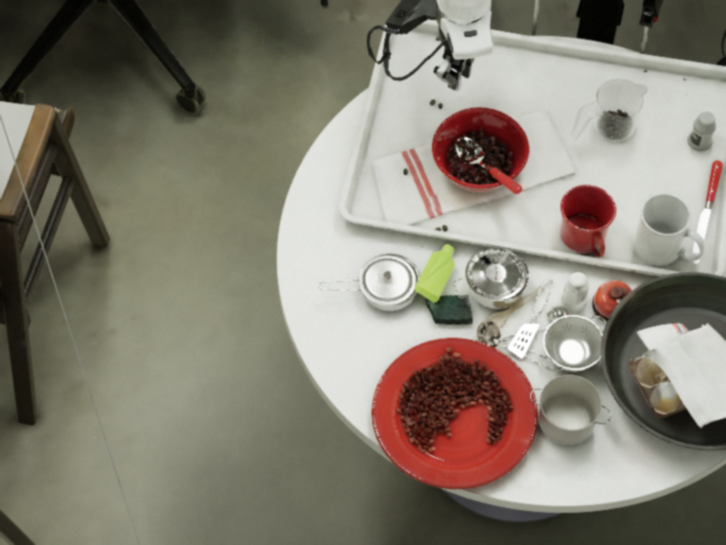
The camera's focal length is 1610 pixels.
> What is the width of the red plate seen at (477, 458), in meters?
0.26
> How far does the red plate seen at (477, 458) sit from the white cloth seen at (702, 382), in meters?
0.36
> Say the depth of the red plate seen at (477, 458). I need it in meters.
2.51
> Estimate the real-world distance between the red bowl seen at (518, 140) and the office chair seen at (77, 8). I need it in meters.
1.38
> Find the distance between the white cloth seen at (702, 382) and the camera. I need it in meters.
2.46
